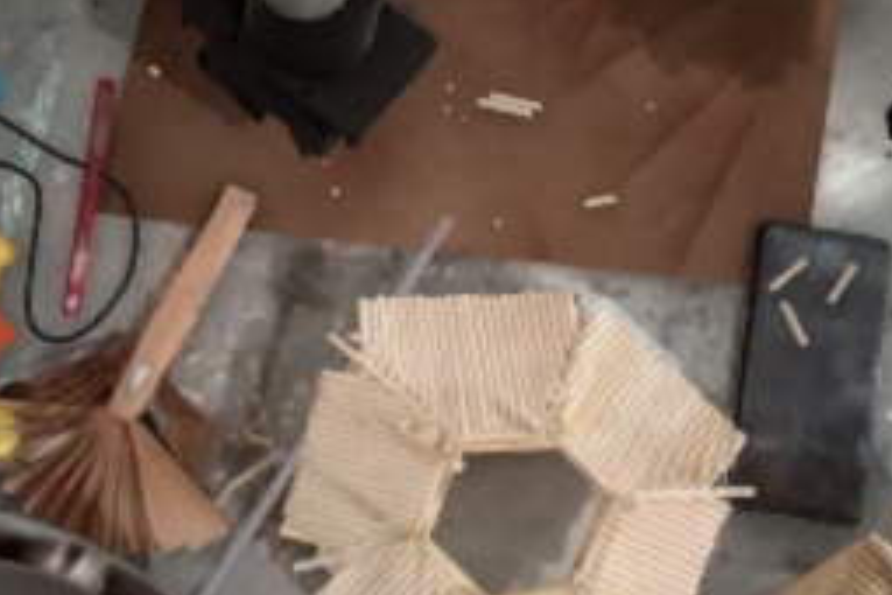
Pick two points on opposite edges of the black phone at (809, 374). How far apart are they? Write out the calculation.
Real span ≈ 16.8 cm
Endpoints: (792, 520), (827, 228)
Span in the image = sqrt((827 - 792)^2 + (520 - 228)^2) = 294 px
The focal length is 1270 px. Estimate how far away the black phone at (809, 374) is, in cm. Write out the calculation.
Depth = focal length * real span / span in the image = 1270 * 16.8 / 294 = 72.6 cm
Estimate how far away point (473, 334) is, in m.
0.628
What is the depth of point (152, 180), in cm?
74.4
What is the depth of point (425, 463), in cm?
61.4
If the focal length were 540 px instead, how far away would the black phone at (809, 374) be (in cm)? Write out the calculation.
Depth = focal length * real span / span in the image = 540 * 16.8 / 294 = 30.9 cm
